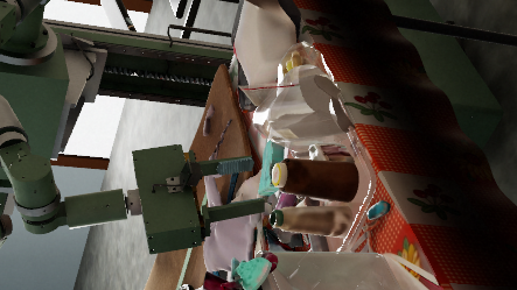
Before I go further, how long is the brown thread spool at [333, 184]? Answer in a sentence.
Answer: Judging from the image, the brown thread spool at [333, 184] is about 0.4 feet long.
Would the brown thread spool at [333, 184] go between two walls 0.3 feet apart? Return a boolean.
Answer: True
